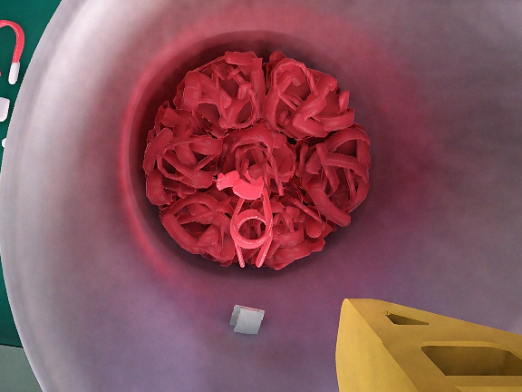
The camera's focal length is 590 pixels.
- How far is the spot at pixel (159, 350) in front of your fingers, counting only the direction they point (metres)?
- Around 0.096 m.
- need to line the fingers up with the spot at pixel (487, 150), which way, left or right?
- Right.
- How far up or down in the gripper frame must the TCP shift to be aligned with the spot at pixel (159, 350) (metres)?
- Down 0.100 m.
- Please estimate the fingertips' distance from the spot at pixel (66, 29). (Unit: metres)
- Around 0.078 m.
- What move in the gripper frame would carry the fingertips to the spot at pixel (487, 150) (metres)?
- Right 0.131 m, down 0.044 m and forward 0.160 m.
